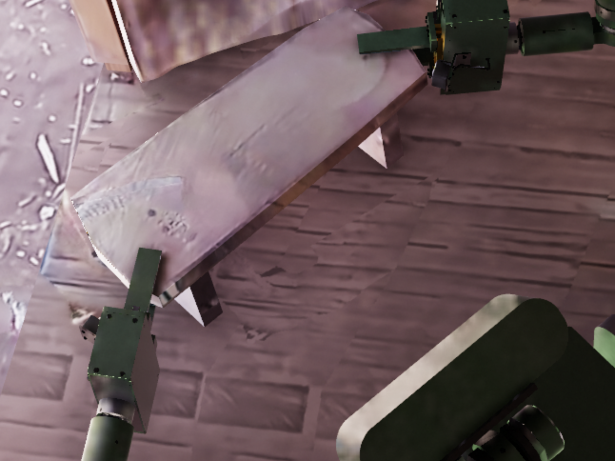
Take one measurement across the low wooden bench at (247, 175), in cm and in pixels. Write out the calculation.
Real size: about 40.8 cm
Opposite edges: (118, 277), (408, 49)
Size in pixels = sqrt((408 - 118)^2 + (277 - 49)^2) = 369 px
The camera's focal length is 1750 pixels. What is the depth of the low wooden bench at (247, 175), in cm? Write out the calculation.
Distance from the camera = focal length * real size / size in pixels = 1750 * 40.8 / 369 = 193.5 cm
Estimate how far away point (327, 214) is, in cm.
203.3
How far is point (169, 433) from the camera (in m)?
1.892
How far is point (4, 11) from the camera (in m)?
2.916
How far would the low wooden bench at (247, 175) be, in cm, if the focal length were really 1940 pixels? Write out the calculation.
Distance from the camera = focal length * real size / size in pixels = 1940 * 40.8 / 369 = 214.5 cm
